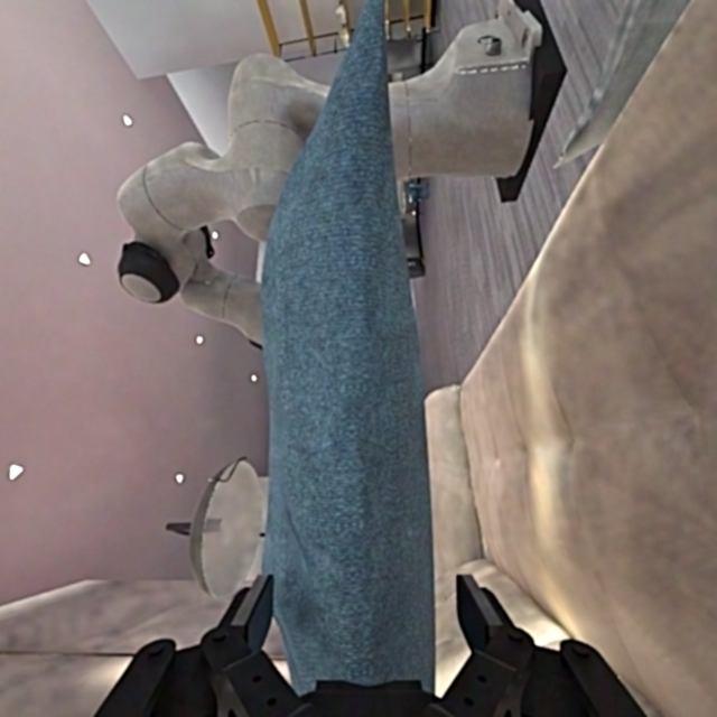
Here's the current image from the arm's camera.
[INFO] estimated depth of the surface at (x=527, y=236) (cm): 151.7
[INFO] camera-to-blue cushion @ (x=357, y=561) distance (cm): 13.6
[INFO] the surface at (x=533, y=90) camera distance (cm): 37.3
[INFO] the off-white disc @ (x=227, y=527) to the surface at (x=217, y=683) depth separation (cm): 109.4
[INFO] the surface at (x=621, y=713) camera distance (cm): 8.9
